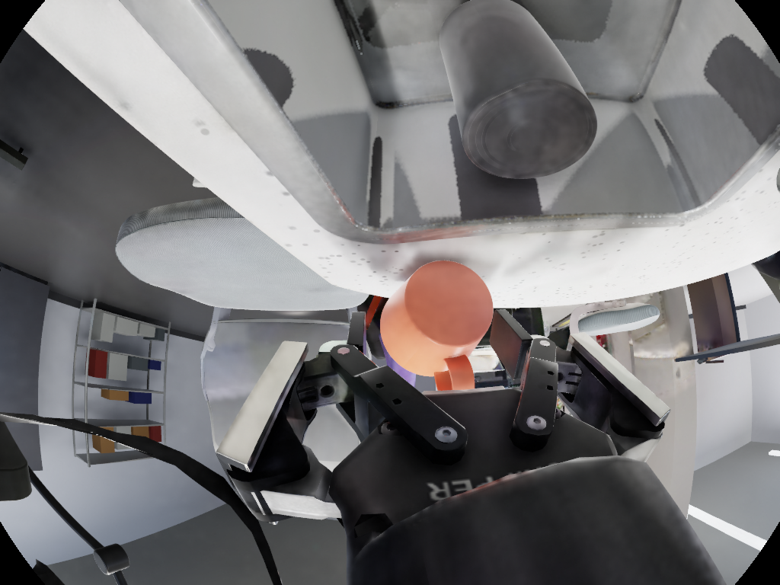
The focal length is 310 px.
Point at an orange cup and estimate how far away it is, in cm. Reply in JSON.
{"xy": [442, 290], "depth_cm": 14.6}
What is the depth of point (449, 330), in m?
0.138
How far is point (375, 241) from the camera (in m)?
0.132
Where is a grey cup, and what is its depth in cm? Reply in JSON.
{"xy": [502, 85], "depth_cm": 6.2}
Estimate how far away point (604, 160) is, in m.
0.107
